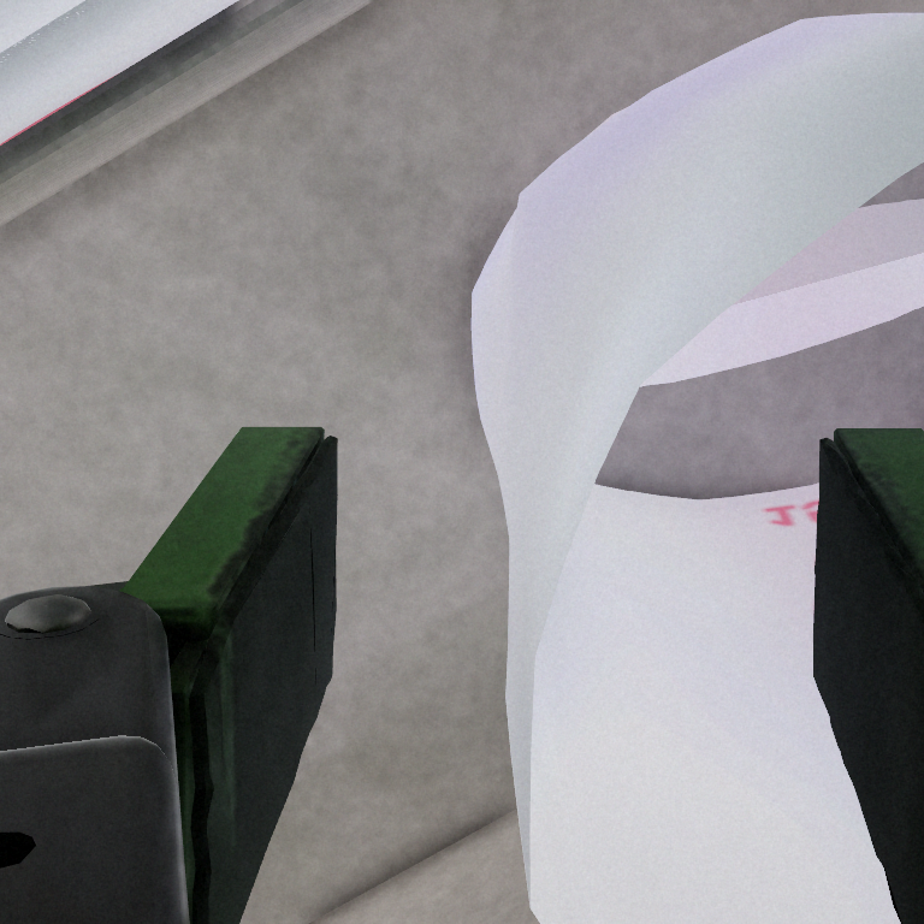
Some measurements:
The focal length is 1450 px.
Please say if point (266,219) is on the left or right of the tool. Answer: Left.
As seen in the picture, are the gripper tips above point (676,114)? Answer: No.
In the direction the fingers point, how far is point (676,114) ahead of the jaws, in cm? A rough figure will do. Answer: ~3 cm.
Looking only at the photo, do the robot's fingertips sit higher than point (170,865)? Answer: Yes.
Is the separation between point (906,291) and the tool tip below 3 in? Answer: No.
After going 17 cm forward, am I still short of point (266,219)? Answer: No.
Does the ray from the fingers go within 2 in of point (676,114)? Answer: Yes.
